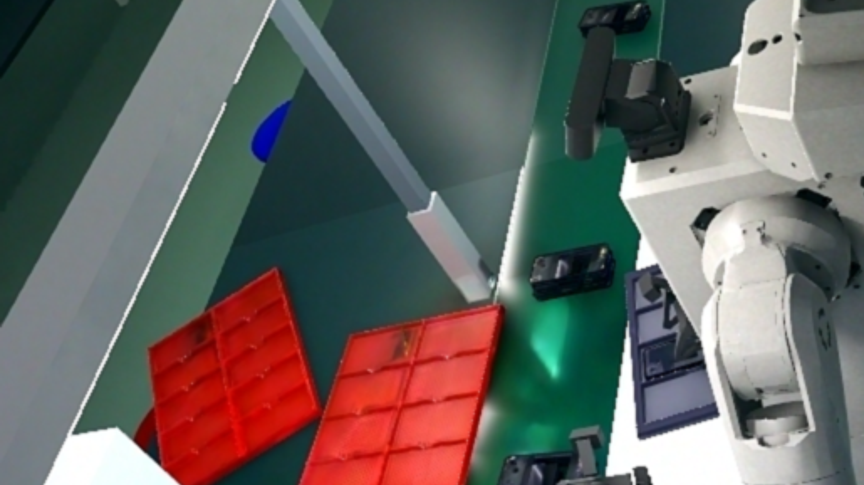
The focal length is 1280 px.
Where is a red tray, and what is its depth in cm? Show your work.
Pixel: (222, 393)
Edge pixels: (157, 429), (301, 339)
Size in the image = √((301 − 157)² + (429 − 339)²) = 170 px
Real size ≈ 36.4 cm
Depth = focal length × real size / size in the image = 1280 × 36.4 / 170 = 274.1 cm
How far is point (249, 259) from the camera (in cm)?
303.1
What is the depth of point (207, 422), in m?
2.655
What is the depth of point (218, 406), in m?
2.673
